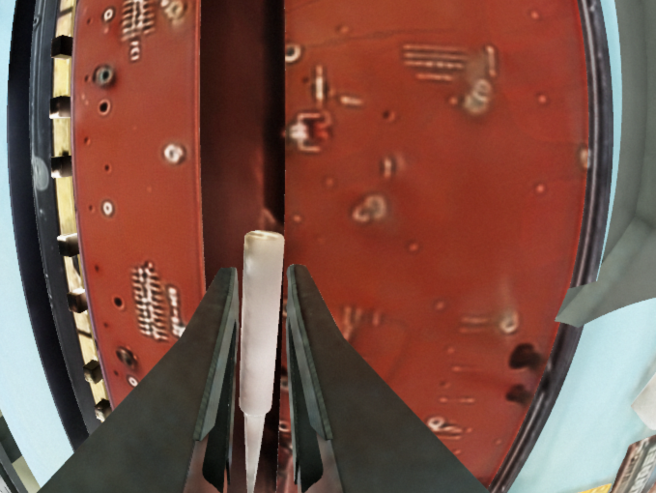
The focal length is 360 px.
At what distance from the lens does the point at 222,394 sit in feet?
0.28

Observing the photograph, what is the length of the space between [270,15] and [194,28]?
29 mm

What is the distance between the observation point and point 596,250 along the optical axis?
9.2cm

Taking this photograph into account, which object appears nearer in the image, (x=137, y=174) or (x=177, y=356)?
(x=177, y=356)

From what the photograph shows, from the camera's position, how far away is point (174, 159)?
3.66 inches

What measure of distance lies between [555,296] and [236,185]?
0.12 meters

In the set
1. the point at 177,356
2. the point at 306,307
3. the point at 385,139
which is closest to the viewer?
the point at 177,356

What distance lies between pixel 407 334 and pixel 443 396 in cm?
3.1

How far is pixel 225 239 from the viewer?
4.80 inches

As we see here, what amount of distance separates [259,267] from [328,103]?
0.176 ft

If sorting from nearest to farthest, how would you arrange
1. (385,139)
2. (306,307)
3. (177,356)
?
(177,356)
(306,307)
(385,139)

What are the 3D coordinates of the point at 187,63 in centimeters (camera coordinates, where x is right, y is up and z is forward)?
(-3.8, 5.1, 8.5)

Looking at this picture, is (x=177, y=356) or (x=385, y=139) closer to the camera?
(x=177, y=356)

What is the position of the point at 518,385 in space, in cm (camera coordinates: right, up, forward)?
(7.3, -5.2, 11.6)

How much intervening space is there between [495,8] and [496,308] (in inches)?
3.73

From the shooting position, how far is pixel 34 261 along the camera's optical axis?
0.13 m

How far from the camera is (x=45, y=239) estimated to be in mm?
120

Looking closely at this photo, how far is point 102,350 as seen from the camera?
118 millimetres

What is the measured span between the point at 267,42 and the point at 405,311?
99mm

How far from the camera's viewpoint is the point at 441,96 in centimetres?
9.6

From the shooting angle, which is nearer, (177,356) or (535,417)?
(177,356)

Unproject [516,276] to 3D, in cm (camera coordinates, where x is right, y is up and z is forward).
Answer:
(6.2, -1.0, 10.7)

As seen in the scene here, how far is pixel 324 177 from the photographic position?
4.23 inches
